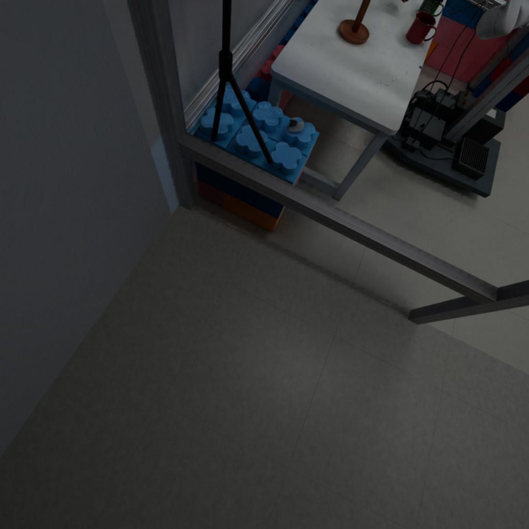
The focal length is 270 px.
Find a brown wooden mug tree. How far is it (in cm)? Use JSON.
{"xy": [348, 28], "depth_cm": 126.8}
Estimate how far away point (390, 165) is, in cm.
179.7
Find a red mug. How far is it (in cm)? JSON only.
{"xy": [419, 22], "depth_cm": 126.3}
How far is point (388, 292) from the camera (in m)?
1.491
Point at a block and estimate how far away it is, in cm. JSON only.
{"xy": [217, 194], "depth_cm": 140.6}
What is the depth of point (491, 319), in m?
1.539
